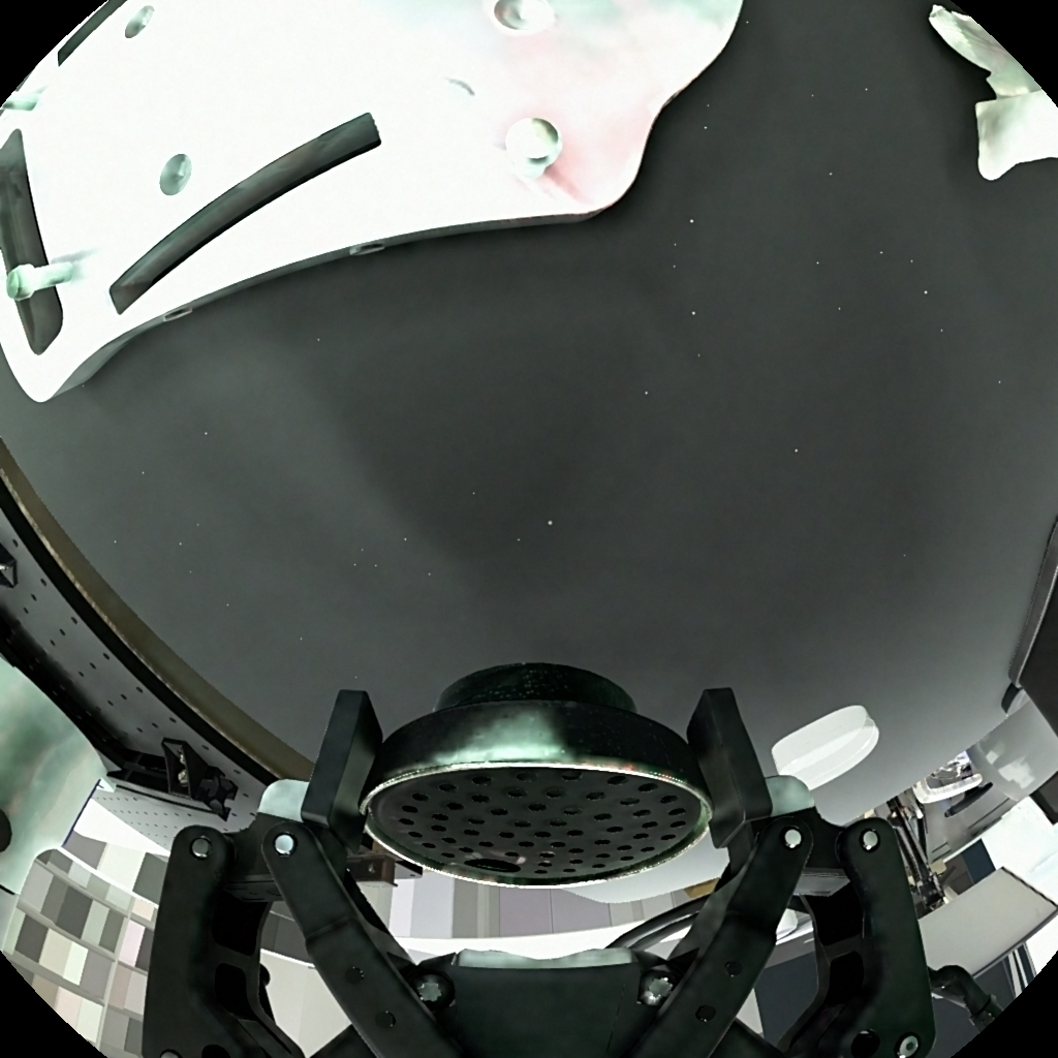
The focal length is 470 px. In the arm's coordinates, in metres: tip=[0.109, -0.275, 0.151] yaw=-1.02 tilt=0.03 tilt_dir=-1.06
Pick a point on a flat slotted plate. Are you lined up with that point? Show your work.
Flat slotted plate: pixel (536, 128)
Where the gripper would land: (529, 563)
Gap right in the image ≈ 0.000 m
Gap up in the image ≈ 0.129 m
Image right, in the arm's axes = (cos(yaw), sin(yaw)) = (cos(-1.02), sin(-1.02)) = (0.523, -0.852)
Image up, in the arm's axes = (-sin(yaw), cos(yaw)) = (0.852, 0.523)
Move = gap right × image right + gap up × image up = 0.000 × (0.523, -0.852) + 0.129 × (0.852, 0.523) = (0.110, 0.067) m
Goal = tip + move = (0.109, -0.275) + (0.110, 0.067) = (0.219, -0.208) m
Length of the move = √(0.110² + 0.067²) = 0.129 m
Lined up (within 0.02 m)? 0.129 ≥ 0.02, so no
